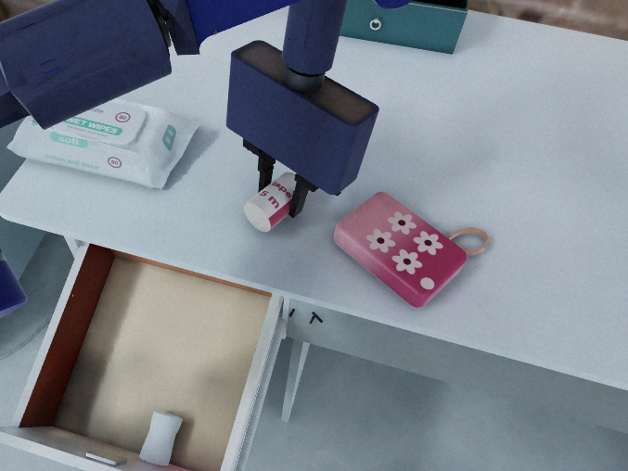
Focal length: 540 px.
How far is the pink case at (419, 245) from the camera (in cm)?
60.1
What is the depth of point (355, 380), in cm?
128.1
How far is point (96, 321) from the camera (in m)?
0.856
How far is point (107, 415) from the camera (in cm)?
81.7
